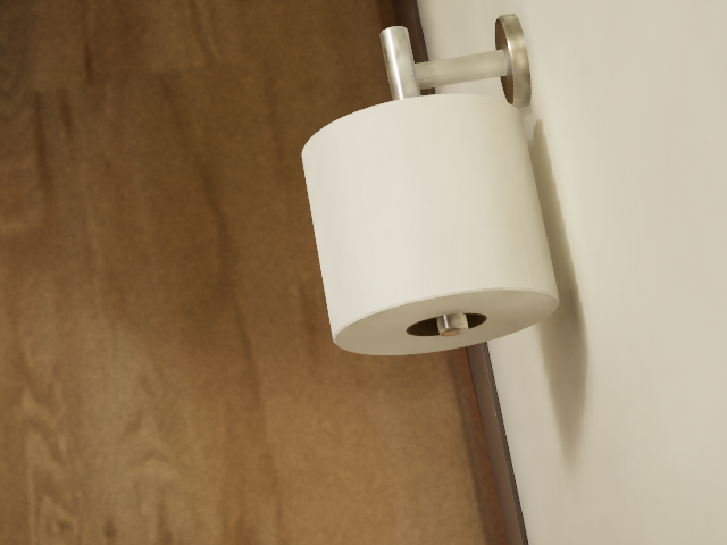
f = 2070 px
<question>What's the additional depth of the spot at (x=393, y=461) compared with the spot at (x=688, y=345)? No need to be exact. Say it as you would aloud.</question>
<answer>Seventy centimetres.</answer>
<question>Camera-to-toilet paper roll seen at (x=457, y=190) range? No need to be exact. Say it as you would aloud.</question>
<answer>One hundred two centimetres.</answer>
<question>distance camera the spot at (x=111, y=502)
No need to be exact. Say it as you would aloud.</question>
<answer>One hundred fifty-one centimetres.</answer>
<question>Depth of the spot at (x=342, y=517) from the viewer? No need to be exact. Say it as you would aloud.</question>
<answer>One hundred fifty centimetres.</answer>
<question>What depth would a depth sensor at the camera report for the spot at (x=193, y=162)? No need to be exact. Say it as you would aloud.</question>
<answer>One hundred fifty-eight centimetres.</answer>
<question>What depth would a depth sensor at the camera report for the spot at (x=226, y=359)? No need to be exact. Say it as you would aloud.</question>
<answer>One hundred fifty-four centimetres.</answer>
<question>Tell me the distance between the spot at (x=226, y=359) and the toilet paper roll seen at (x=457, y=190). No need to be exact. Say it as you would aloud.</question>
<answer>Fifty-five centimetres.</answer>
